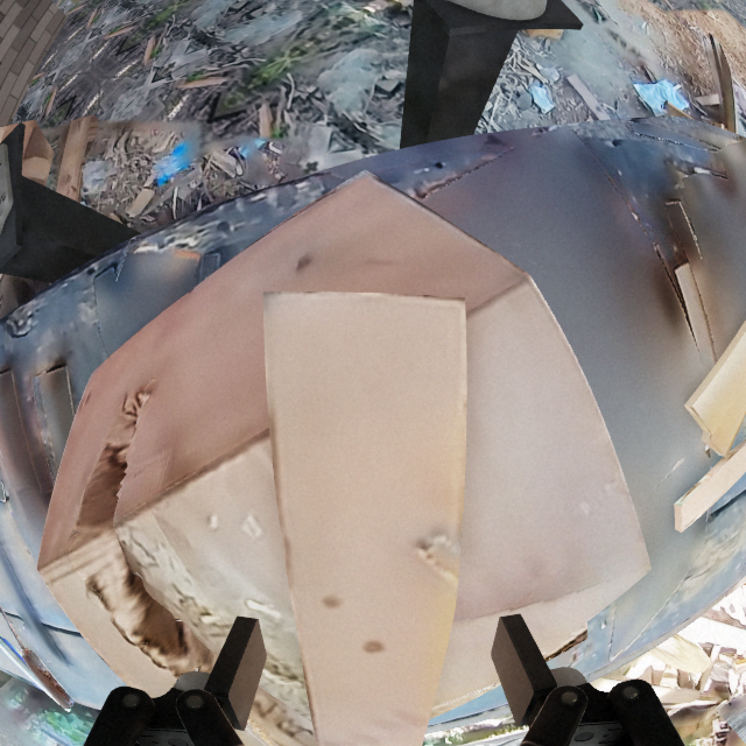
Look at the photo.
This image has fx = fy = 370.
How far ahead of your fingertips is the long narrow lath, counting only the way the gripper faces (cm)? Number only.

15.9

Looking at the gripper, is the long narrow lath off to its left or its right?

right

Is pixel column 293, row 486 right of the gripper or left of it?

left

Relative to the gripper, how far over to the left or right is pixel column 64, row 523 (cm)? Number only. Positive means left.

18.9

In a straight line, how far is pixel column 392, row 385 from the fingertips (cm)? Number only.

9.3

How far forward must the end effector still travel before its fingertips come level with pixel column 64, row 523 (cm)? Number only.

3.5

Please tell me how far I should go up or down in the gripper's frame to center on pixel column 293, row 486. Give it in cm. Number only. Use signs: + is up.

5.7

